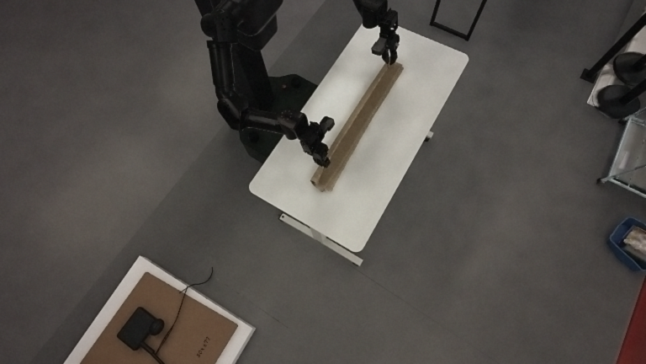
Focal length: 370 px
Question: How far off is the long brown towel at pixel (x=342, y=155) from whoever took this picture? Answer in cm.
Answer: About 175 centimeters.

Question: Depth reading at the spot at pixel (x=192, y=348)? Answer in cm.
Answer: About 212 centimeters.

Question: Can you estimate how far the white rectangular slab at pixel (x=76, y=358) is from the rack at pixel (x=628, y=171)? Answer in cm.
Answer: About 345 centimeters.

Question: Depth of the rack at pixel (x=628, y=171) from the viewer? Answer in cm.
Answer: About 224 centimeters.

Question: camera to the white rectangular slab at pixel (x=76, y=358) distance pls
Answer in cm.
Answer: About 213 centimeters.

